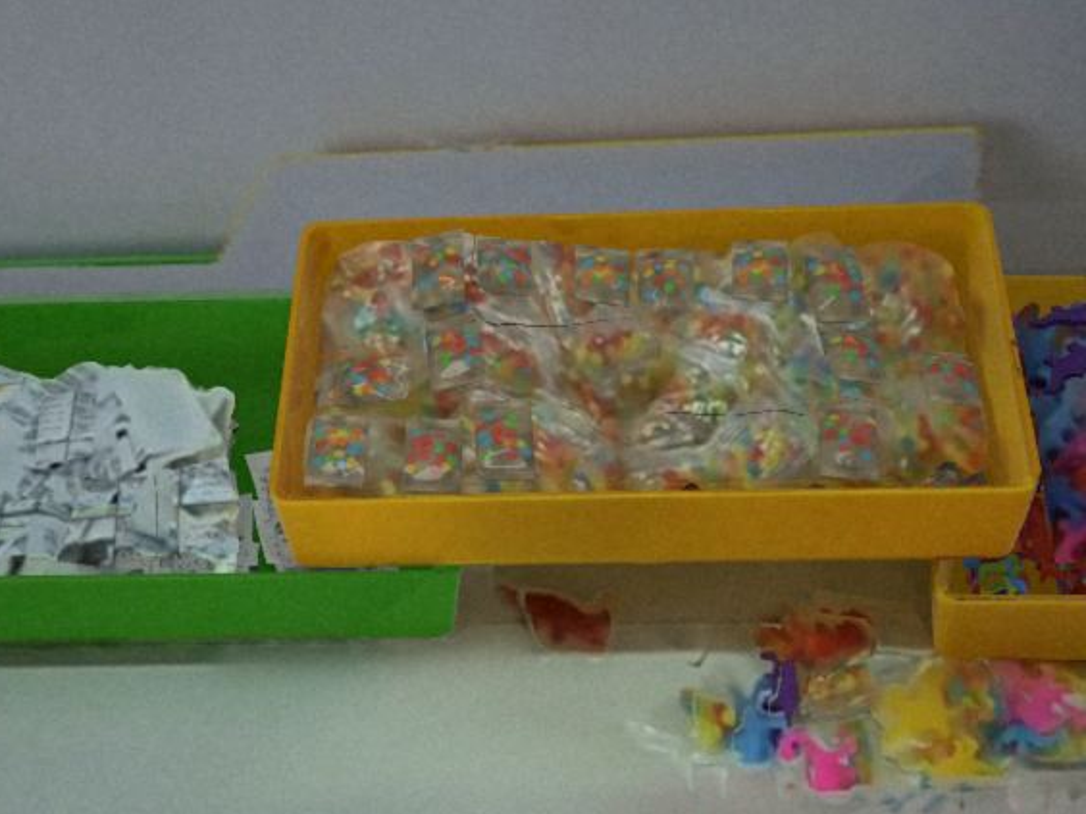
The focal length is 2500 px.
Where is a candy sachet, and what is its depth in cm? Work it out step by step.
Location: (326, 460)
Edges: (310, 447), (365, 454)
Apparent size = √((365 − 310)² + (454 − 447)²) = 55 px
Physical size ≈ 1.8 cm
Distance from the camera = focal length × physical size ÷ apparent size = 2500 × 1.8 ÷ 55 = 81.8 cm
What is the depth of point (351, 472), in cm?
81.3
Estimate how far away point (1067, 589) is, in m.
0.81
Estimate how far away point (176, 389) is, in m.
0.89
